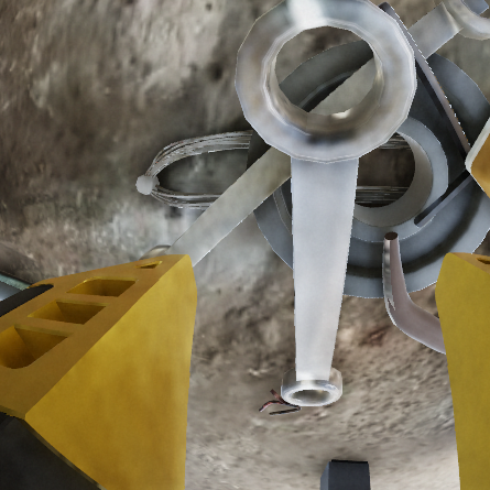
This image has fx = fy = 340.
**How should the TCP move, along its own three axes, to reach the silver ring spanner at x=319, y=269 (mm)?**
In the end effector's own frame, reaching the silver ring spanner at x=319, y=269 takes a move of 5 millimeters to the right, 35 millimeters down and 44 millimeters forward.

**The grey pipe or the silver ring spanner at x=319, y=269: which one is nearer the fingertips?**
Closer one's the silver ring spanner.

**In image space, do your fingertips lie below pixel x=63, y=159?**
Yes.

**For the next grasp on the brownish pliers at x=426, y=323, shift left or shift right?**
Looks like right.

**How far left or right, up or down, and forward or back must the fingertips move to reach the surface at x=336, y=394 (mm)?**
I'd say 26 millimeters to the right, 161 millimeters down and 58 millimeters forward.

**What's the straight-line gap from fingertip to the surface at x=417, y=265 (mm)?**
The surface at x=417, y=265 is 98 millimeters away.

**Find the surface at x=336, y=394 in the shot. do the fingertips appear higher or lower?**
The fingertips are higher in the shot.

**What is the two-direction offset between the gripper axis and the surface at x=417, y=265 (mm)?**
In the gripper's own frame, pointing the fingers straight at the surface at x=417, y=265 calls for a shift of 57 millimeters to the right and 50 millimeters down.

